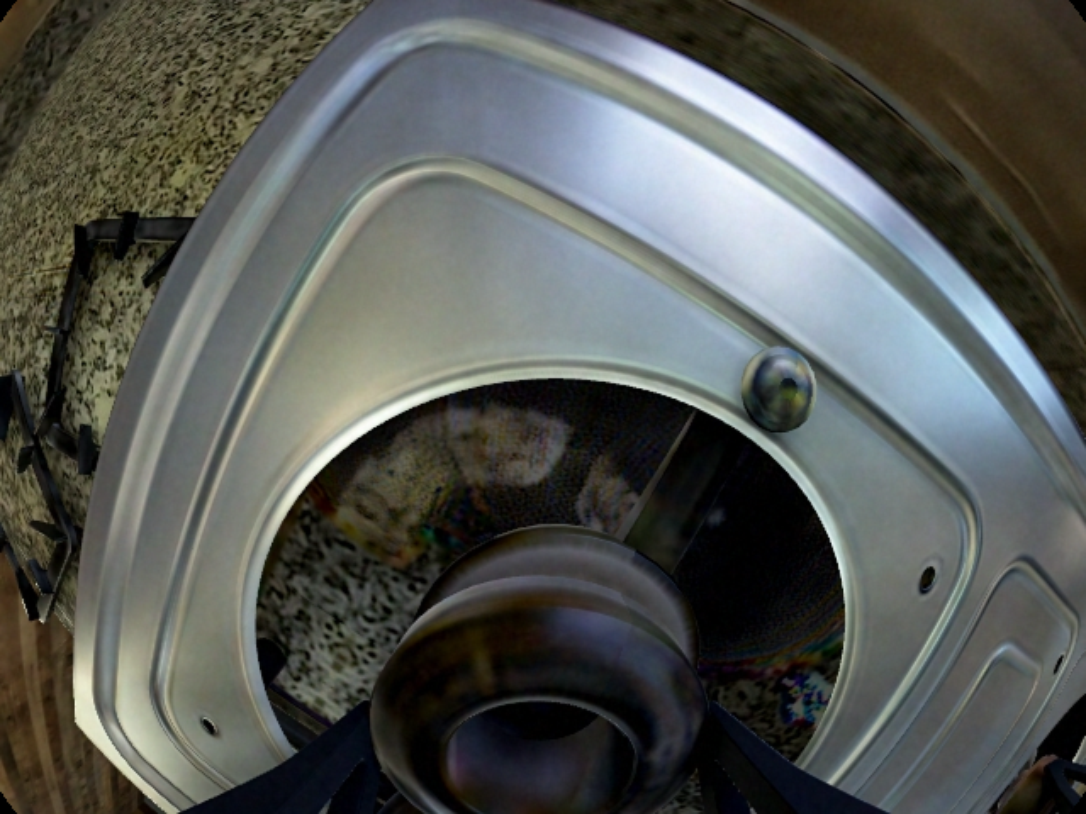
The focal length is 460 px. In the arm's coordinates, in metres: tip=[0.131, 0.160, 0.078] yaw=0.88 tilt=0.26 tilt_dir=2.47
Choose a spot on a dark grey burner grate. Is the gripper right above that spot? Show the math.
Dark grey burner grate: pixel (60, 568)
Spot straight below the gripper: (542, 566)
Error right in the image ≈ -0.388 m
Error up in the image ≈ -0.052 m
Image right, in the arm's axes = (cos(yaw), sin(yaw)) = (cos(0.88), sin(0.88)) = (0.637, 0.771)
Image up, in the arm's axes = (-sin(yaw), cos(yaw)) = (-0.771, 0.637)
Move = error right × image right + error up × image up = -0.388 × (0.637, 0.771) + (-0.052) × (-0.771, 0.637) = (-0.207, -0.332) m
New position = tip + move = (0.131, 0.160) + (-0.207, -0.332) = (-0.076, -0.172) m
Distance to move = √((-0.207)² + (-0.332)²) = 0.391 m
Lined up (within 0.02 m)? 0.391 ≥ 0.02, so no
